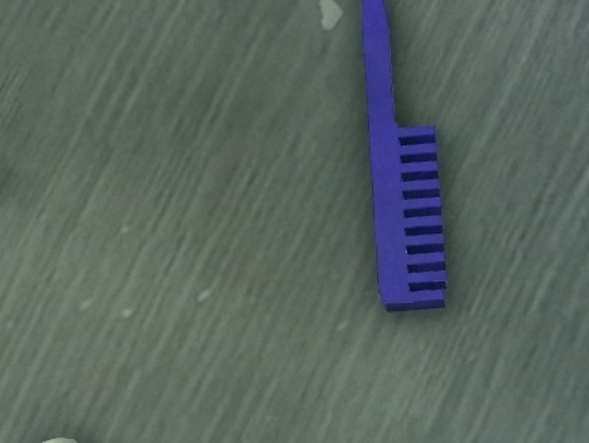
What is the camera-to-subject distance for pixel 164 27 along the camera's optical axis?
87.5 centimetres

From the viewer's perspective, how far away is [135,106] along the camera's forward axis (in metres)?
0.864

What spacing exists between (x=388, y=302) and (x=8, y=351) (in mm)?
114

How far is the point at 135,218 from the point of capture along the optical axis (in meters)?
0.846

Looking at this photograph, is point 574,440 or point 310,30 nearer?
point 574,440

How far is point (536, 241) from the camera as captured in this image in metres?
0.831

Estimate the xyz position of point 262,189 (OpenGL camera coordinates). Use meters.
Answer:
(-0.010, 0.010, -0.847)

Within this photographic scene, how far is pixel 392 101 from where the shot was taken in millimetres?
849

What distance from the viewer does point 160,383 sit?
821 millimetres

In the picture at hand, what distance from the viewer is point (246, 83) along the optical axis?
0.864 meters

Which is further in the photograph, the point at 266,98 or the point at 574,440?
the point at 266,98

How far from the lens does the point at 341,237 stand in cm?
83.7

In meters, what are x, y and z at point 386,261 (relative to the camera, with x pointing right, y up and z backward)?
(0.027, -0.012, -0.825)

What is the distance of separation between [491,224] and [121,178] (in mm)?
114

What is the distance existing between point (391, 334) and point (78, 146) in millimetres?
117

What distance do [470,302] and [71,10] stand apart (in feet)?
0.532
